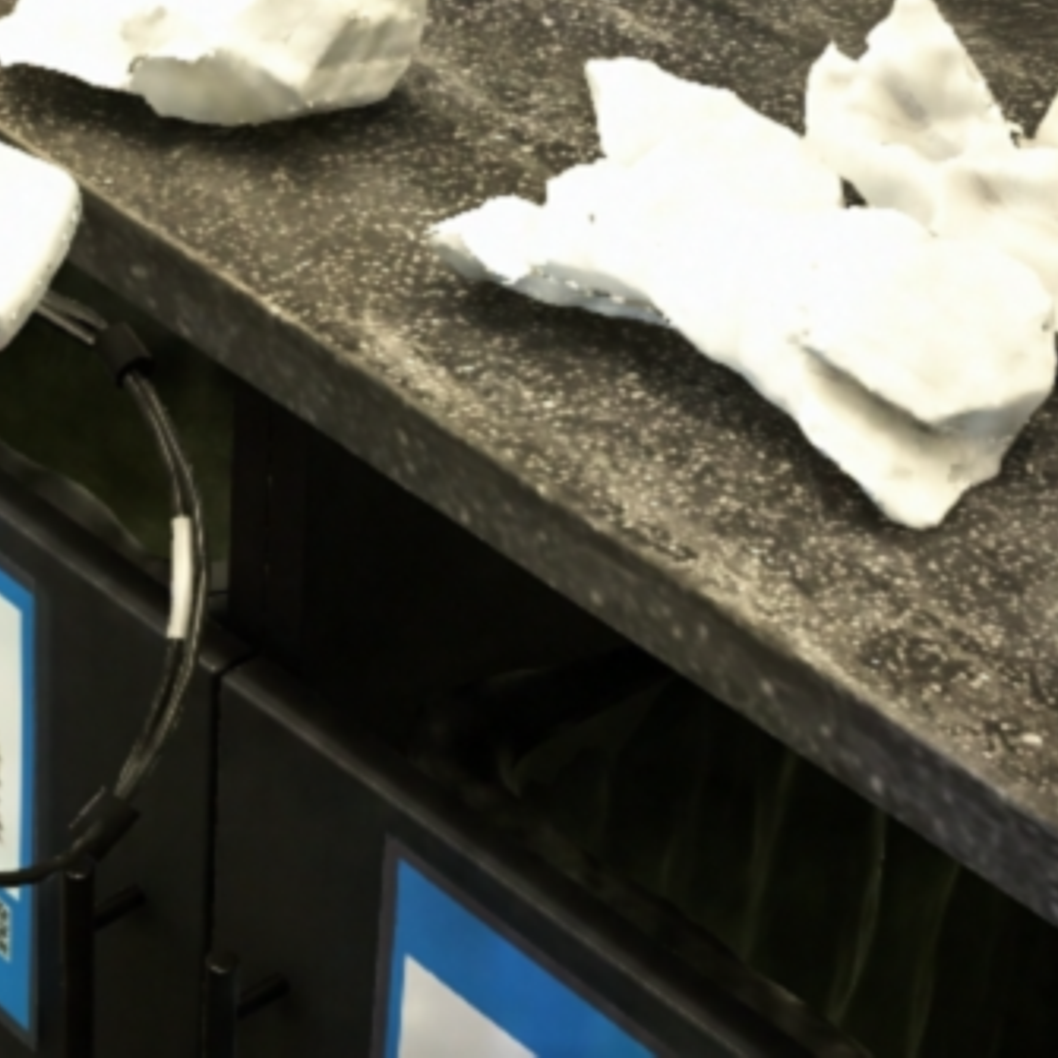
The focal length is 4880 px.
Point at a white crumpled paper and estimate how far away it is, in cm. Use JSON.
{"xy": [898, 405], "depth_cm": 150.7}
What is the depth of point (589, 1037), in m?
1.626
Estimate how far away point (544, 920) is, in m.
1.625
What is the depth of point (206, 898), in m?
1.789
